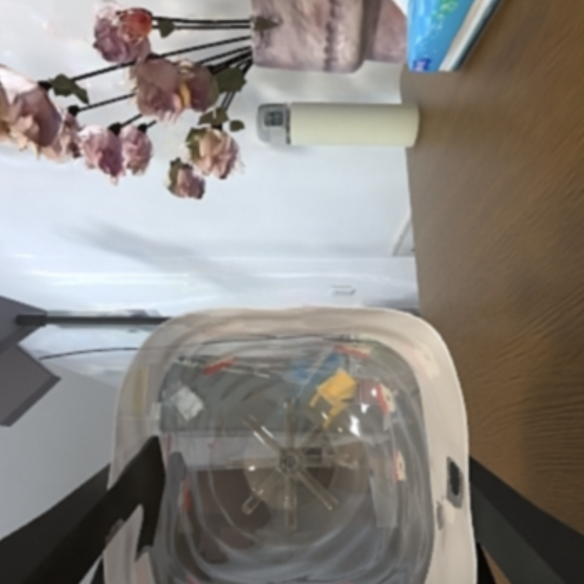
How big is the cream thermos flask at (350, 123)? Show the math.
Real size ~ 18.9 cm
Edge pixels: (291, 123), (417, 125)
Apparent size = sqrt((417 - 291)**2 + (125 - 123)**2) = 126 px
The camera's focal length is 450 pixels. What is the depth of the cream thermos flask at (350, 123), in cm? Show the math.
Depth = focal length * real size / apparent size = 450 * 18.9 / 126 = 67.5 cm
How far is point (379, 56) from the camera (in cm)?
62.9
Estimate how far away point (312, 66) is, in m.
0.63
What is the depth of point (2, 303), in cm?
112.2
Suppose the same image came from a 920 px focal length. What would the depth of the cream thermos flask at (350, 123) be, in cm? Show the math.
Depth = focal length * real size / apparent size = 920 * 18.9 / 126 = 138.0 cm
